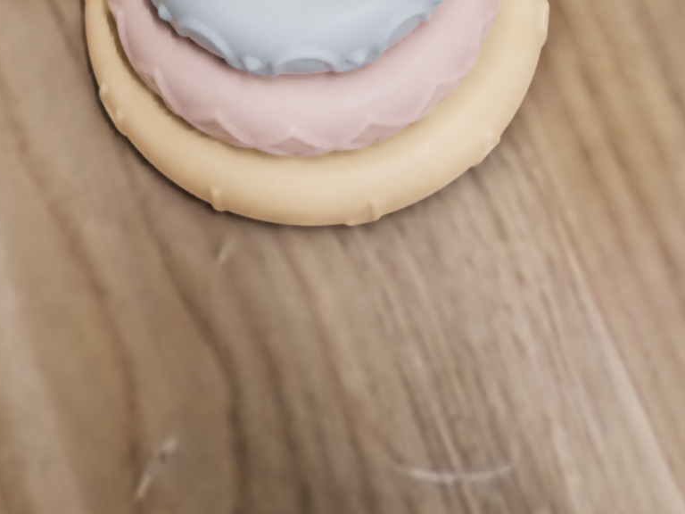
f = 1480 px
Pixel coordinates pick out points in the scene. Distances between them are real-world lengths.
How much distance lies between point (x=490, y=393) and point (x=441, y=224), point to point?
The straight-line distance between point (x=490, y=393) and point (x=441, y=224) is 36 mm.
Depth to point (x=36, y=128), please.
In camera coordinates, point (x=36, y=128) has a depth of 308 mm.
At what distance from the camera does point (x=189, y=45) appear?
In camera coordinates, point (x=189, y=45) has a depth of 273 mm.
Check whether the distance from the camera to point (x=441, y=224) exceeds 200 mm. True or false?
True
